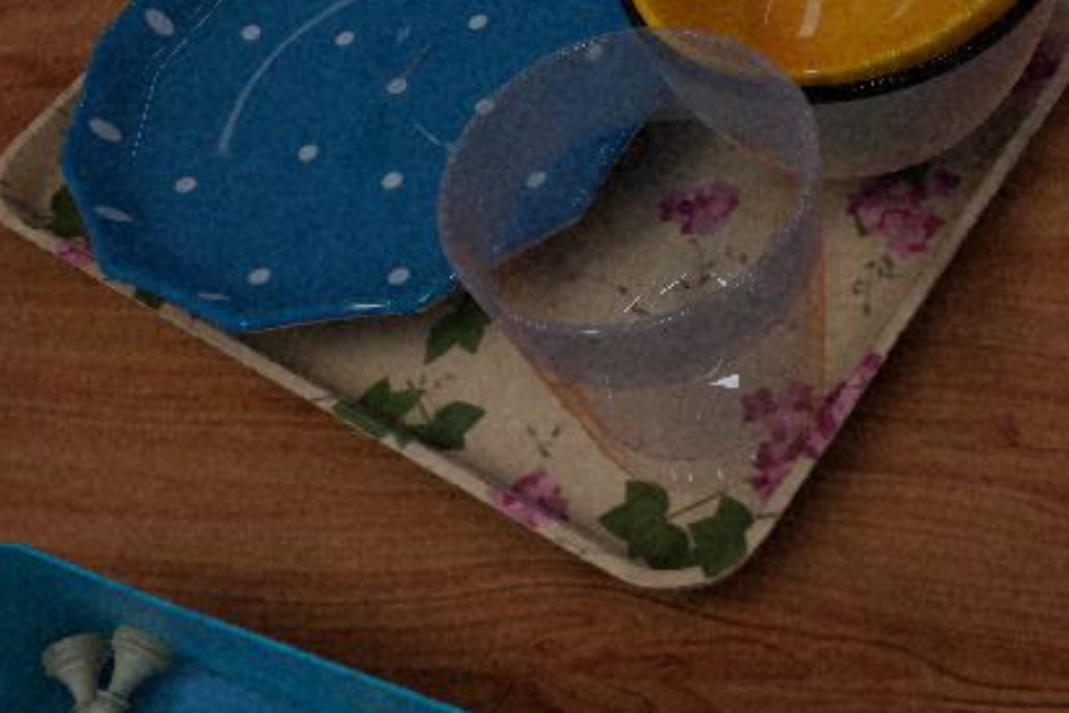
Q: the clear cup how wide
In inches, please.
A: 3.1
